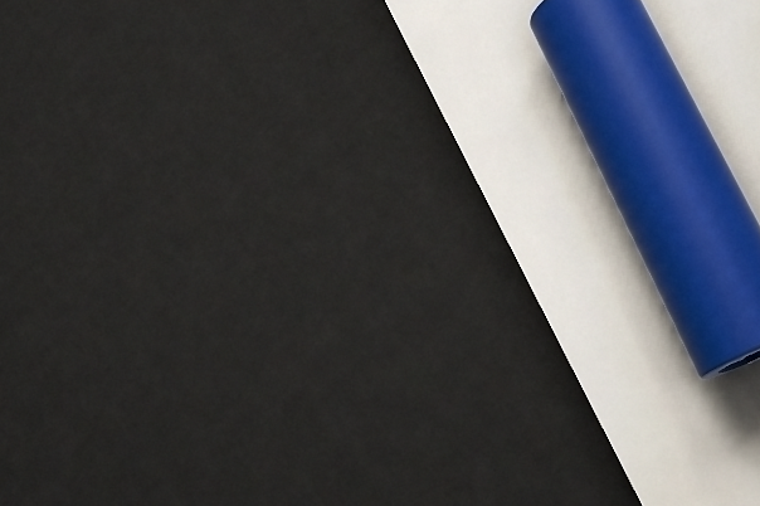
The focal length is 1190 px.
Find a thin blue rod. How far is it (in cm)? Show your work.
Location: (686, 259)
Edges: (612, 197), (717, 145)
Apparent size = √((717 - 612)² + (197 - 145)²) = 117 px
Physical size ≈ 1.4 cm
Distance from the camera = focal length · physical size / apparent size = 1190 · 1.4 / 117 = 14.2 cm
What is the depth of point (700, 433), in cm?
14.3
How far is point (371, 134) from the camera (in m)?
0.171
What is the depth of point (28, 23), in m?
0.192
